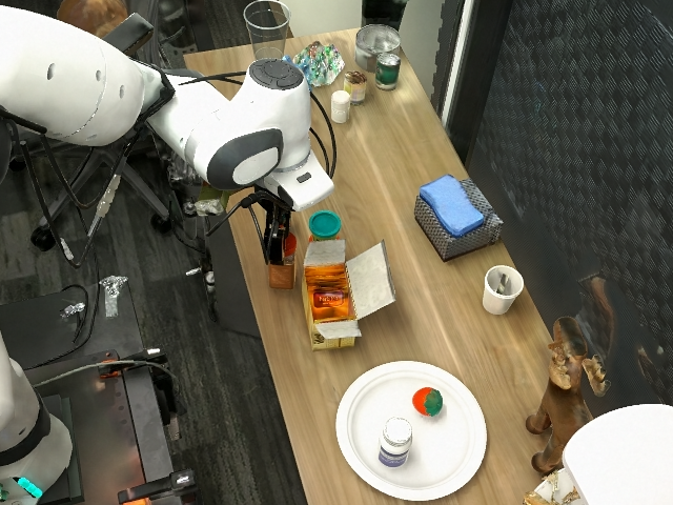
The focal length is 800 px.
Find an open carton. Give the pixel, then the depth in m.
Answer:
(367, 293), 1.220 m

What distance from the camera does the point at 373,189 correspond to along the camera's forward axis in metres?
1.477

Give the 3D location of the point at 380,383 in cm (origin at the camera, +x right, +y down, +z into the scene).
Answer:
(6.7, 20.0, 122.5)

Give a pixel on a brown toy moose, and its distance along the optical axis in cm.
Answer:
(571,407), 109.6 cm

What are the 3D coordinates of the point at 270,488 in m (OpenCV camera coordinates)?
(-0.180, 0.648, 2.210)

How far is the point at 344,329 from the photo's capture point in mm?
1189

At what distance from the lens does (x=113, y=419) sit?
128.2 cm

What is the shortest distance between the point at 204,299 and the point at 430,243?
1.318m

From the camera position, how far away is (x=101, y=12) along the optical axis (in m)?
2.304

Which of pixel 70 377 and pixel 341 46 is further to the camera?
pixel 341 46

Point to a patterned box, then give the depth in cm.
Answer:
(484,206), 138.1 cm

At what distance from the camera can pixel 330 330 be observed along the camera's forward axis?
46.71 inches

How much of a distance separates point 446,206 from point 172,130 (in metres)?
0.523

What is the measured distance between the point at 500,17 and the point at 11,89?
932mm

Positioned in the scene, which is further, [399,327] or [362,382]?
[399,327]

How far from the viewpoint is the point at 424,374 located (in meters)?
1.231

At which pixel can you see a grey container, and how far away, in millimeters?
[364,56], 1650 millimeters

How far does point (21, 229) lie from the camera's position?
270.8cm

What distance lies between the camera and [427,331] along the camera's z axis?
1296mm

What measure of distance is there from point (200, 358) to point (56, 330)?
1073 millimetres

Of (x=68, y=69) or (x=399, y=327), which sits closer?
(x=68, y=69)
